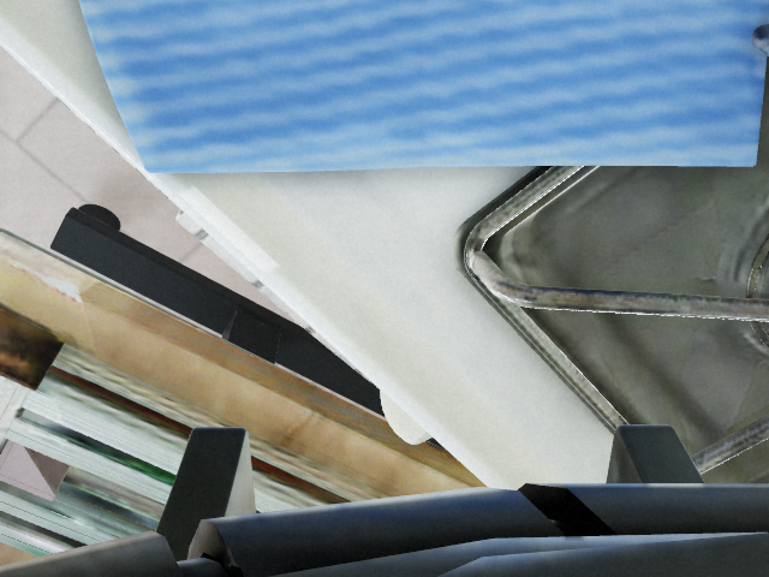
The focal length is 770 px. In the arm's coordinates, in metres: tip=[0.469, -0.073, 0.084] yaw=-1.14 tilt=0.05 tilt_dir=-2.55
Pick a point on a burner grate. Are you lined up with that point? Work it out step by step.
Burner grate: at (735, 308)
Where the gripper would land: (403, 131)
Offset right in the picture ≈ 0.099 m
Offset up in the picture ≈ -0.046 m
Picture right, in the arm's axes = (cos(yaw), sin(yaw)) = (cos(-1.14), sin(-1.14)) = (0.418, -0.909)
Picture up, in the arm's axes = (-sin(yaw), cos(yaw)) = (0.909, 0.418)
Move = offset right × picture right + offset up × picture up = 0.099 × (0.418, -0.909) + (-0.046) × (0.909, 0.418) = (0.000, -0.109) m
Target = tip + move = (0.469, -0.073) + (0.000, -0.109) = (0.469, -0.182) m
Length of the move = √(0.000² + (-0.109)²) = 0.109 m
Lined up (within 0.02 m)? 0.109 ≥ 0.02, so no
